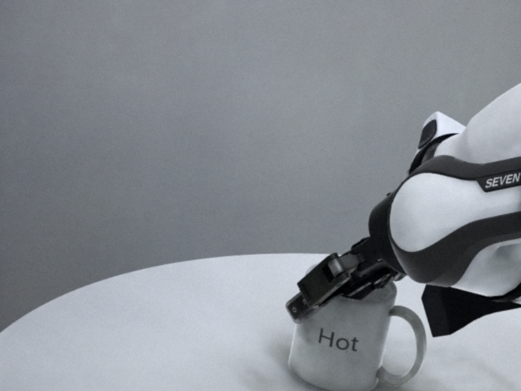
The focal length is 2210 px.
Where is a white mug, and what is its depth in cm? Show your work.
Position in the image: (356, 351)
Edges: (288, 364), (423, 325)
Apparent span = √((423 − 288)² + (364 − 325)²) = 141 px
Actual span ≈ 13.0 cm
Depth = focal length × actual span / apparent span = 2210 × 13.0 / 141 = 203.8 cm
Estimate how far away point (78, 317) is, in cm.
202.1
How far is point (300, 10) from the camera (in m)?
2.439
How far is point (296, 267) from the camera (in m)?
2.218
